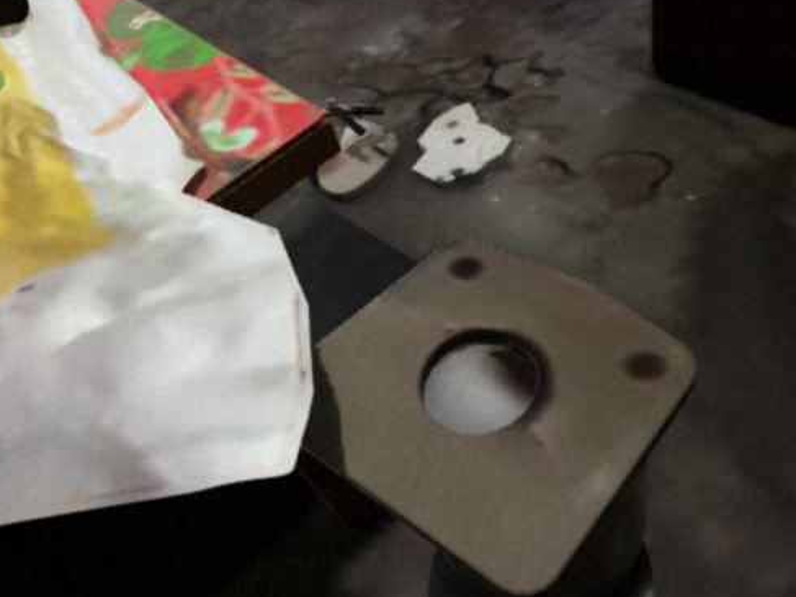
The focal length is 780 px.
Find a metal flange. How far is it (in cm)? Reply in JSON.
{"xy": [455, 498], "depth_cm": 24.2}
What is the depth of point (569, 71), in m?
0.90
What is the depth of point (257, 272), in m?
0.25
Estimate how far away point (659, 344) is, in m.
0.27
